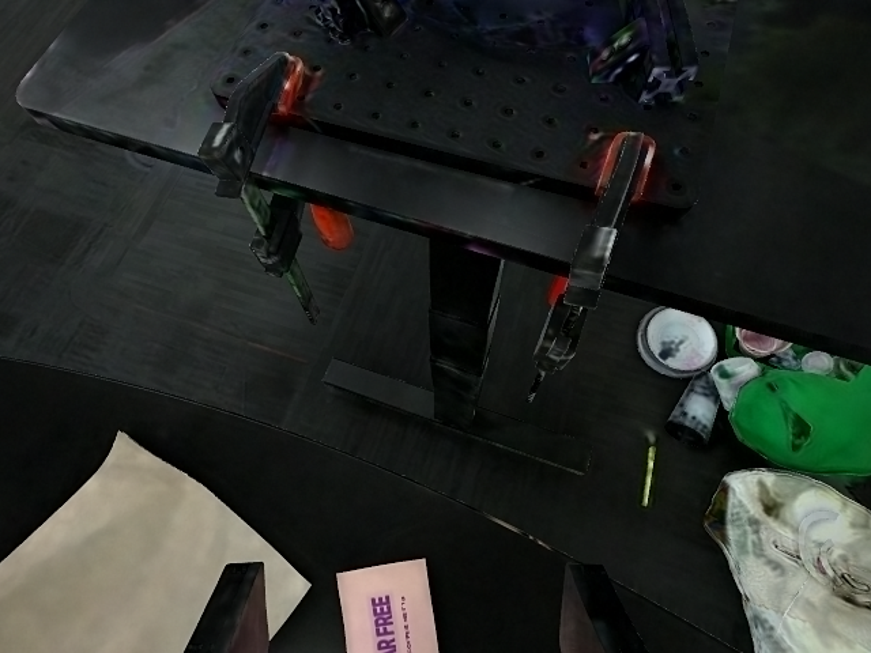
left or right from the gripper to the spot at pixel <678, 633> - right
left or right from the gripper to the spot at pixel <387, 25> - left
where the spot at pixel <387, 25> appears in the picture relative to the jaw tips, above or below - above
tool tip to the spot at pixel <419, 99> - 29 cm
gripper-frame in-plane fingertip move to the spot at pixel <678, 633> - right: 10 cm; down: 8 cm
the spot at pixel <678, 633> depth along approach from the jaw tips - 7 cm
